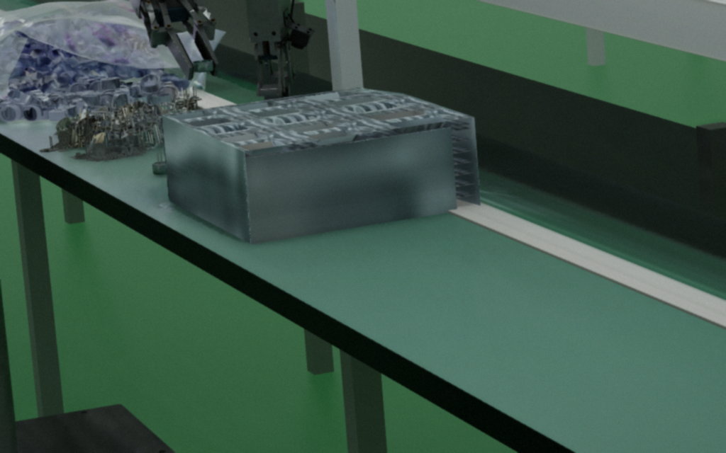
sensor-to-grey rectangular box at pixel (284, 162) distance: 3.27 m
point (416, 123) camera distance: 3.36 m
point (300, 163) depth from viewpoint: 3.27 m
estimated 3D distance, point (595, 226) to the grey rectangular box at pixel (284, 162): 0.36 m
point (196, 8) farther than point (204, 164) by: 0.52 m
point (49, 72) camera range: 4.43 m
